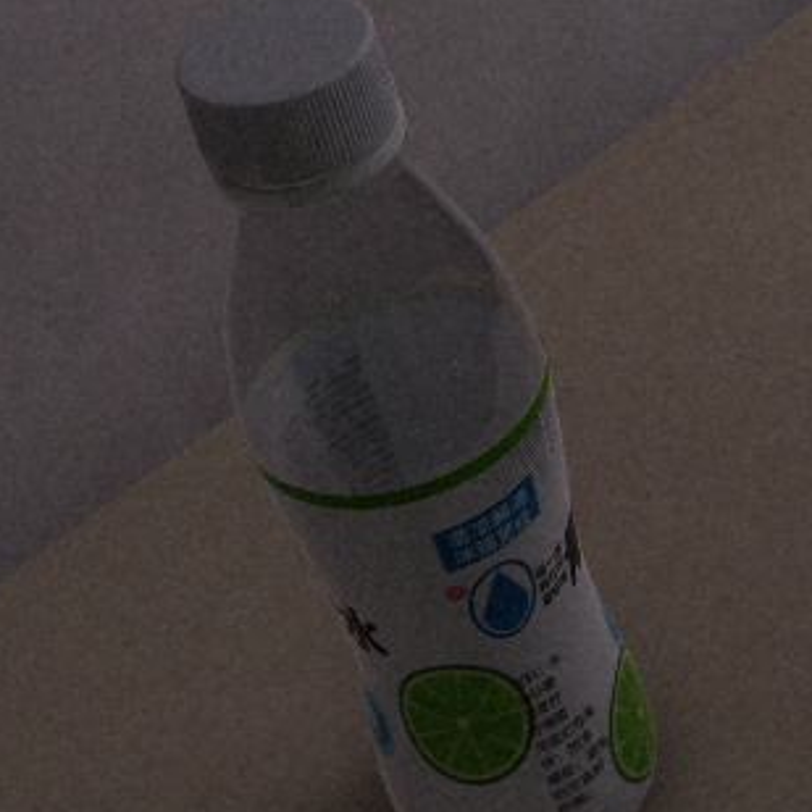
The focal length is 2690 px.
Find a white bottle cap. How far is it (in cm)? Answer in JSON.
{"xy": [248, 61], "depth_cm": 52.6}
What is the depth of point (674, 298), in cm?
81.5
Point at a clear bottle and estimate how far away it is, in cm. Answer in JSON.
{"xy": [369, 384], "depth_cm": 54.9}
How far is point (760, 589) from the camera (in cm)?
71.7
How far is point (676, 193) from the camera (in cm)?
85.3
